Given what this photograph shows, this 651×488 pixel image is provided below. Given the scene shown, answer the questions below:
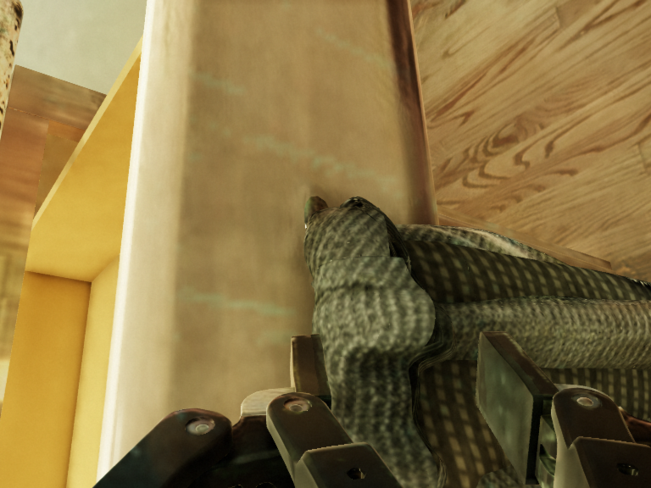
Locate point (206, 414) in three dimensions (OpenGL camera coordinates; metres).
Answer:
(-0.022, -0.032, -0.115)

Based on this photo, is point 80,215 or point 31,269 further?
point 31,269

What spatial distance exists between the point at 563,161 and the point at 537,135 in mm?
83

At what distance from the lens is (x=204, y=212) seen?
200 millimetres

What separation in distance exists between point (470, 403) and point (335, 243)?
0.215 feet

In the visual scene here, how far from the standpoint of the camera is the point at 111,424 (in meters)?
0.169

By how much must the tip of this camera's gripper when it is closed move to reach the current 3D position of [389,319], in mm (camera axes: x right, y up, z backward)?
(-1, 12, -8)

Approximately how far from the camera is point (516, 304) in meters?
0.216

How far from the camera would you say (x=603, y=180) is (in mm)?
1024

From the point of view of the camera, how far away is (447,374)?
197mm

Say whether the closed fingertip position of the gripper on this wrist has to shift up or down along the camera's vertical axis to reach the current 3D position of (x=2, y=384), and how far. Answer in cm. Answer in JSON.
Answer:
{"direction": "down", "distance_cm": 5.3}

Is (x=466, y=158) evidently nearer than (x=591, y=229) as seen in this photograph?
No

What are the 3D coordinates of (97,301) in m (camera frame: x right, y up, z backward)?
(-0.240, -0.060, -0.639)

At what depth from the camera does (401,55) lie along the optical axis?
30.4 centimetres

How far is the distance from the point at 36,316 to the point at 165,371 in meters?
0.523

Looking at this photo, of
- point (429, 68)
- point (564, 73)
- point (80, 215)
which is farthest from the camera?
point (429, 68)

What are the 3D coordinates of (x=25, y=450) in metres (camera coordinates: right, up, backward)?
(-0.288, -0.198, -0.579)

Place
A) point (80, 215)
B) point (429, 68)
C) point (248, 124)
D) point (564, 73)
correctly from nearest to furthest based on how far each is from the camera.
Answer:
point (248, 124) < point (80, 215) < point (564, 73) < point (429, 68)

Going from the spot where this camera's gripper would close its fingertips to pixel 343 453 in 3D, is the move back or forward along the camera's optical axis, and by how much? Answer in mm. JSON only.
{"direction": "back", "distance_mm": 74}

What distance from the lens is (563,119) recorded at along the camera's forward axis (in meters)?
1.113

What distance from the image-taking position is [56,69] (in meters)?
1.179

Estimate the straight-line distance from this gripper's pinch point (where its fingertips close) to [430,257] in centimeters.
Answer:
5.7

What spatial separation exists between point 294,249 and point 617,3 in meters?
1.075

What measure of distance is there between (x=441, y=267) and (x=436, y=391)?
0.143ft

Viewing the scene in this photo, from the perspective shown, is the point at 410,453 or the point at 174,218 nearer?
the point at 410,453

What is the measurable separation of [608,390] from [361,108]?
148 mm

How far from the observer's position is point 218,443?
4.23 inches
